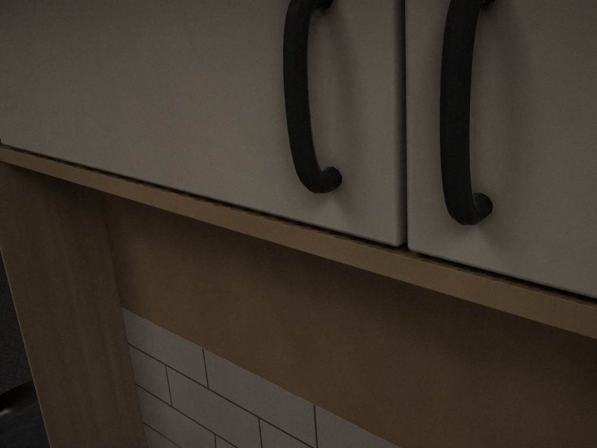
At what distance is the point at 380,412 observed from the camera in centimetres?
32.6

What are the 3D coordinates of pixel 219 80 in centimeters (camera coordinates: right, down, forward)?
(-2.9, -5.3, 23.7)

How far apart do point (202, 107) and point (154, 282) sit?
223mm

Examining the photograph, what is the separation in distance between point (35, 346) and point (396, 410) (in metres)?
0.27

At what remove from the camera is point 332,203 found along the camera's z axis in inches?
8.51

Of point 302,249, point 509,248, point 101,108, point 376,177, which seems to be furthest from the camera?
point 101,108

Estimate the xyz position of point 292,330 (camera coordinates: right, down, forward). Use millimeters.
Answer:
(-3, 59, 355)

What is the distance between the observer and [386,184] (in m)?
0.20

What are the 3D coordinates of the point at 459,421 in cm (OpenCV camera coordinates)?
(7.3, 8.9, 29.1)

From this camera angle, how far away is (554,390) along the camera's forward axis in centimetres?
25.3

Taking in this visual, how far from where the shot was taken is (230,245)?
0.37 m

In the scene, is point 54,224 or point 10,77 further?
point 54,224

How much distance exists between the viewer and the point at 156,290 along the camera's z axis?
44.6 cm

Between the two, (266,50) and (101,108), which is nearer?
(266,50)

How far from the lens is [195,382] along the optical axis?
44.7 centimetres

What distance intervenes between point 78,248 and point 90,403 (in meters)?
0.12

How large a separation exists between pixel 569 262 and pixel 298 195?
0.311ft

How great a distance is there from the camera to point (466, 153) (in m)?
0.16

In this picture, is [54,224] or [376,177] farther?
[54,224]

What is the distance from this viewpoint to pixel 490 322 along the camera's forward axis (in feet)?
0.86

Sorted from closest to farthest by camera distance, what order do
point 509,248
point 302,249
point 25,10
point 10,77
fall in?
point 509,248 → point 302,249 → point 25,10 → point 10,77

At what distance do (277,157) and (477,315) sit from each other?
4.31 inches
